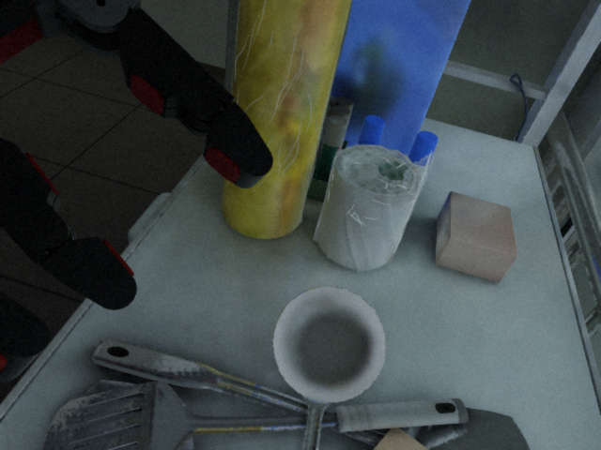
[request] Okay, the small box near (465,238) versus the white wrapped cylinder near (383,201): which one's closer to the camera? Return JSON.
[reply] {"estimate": "white wrapped cylinder"}
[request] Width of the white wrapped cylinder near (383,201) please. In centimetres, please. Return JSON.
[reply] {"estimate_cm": 9.1}
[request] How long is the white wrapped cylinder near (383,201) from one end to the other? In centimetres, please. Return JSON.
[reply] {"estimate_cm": 13.5}
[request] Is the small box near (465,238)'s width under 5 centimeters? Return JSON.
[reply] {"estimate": false}
